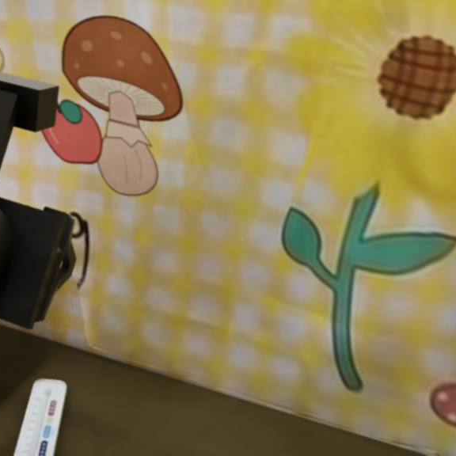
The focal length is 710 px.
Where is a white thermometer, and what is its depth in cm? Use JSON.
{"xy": [39, 424], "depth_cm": 57.9}
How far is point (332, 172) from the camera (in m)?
0.55
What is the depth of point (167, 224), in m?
0.61
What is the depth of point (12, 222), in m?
0.40
